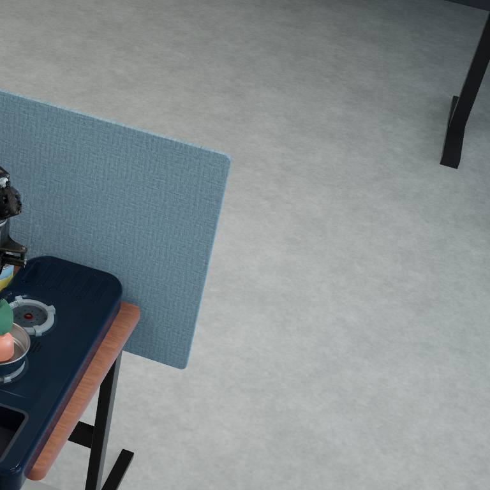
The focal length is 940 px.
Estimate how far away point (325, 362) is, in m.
2.601
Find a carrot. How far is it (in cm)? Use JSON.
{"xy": [2, 310], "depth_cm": 130.2}
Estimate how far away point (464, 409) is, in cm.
252.2
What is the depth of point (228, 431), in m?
2.326
